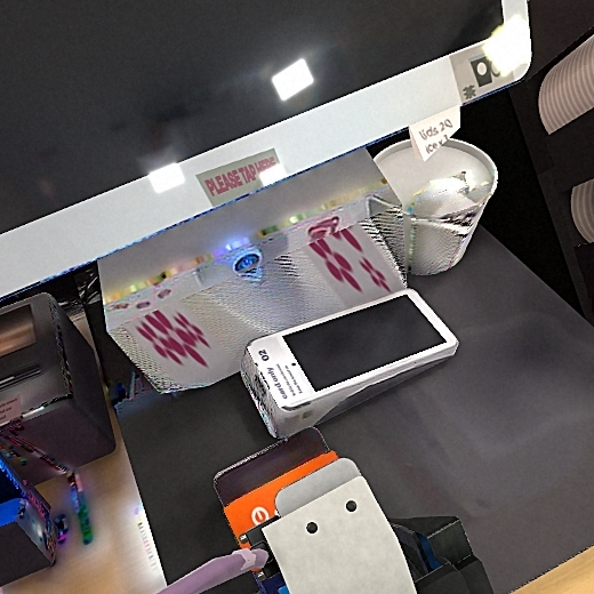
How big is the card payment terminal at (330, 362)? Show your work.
True size ~ 17.5 cm
Edges: (251, 395), (439, 319)
Size in the image = sqrt((439 - 251)**2 + (395 - 319)**2) = 203 px
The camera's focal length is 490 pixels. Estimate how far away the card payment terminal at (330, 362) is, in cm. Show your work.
Depth = focal length * true size / size in the image = 490 * 17.5 / 203 = 42.2 cm
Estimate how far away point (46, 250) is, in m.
0.26
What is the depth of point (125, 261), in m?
0.32
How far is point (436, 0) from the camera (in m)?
0.27
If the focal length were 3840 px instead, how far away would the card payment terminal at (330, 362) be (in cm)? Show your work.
Depth = focal length * true size / size in the image = 3840 * 17.5 / 203 = 331.0 cm
